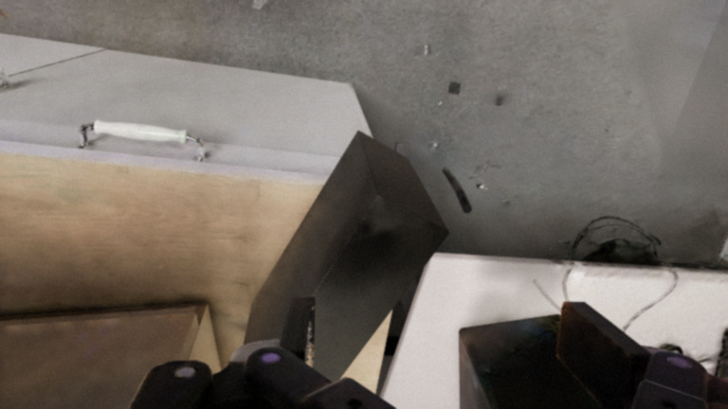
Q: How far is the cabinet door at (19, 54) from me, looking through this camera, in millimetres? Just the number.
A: 904
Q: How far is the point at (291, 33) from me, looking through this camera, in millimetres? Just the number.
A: 1232
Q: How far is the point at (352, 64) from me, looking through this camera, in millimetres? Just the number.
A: 1282
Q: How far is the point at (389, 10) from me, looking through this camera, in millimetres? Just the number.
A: 1232
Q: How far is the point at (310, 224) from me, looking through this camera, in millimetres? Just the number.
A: 445
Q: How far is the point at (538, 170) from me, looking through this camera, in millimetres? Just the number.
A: 1479
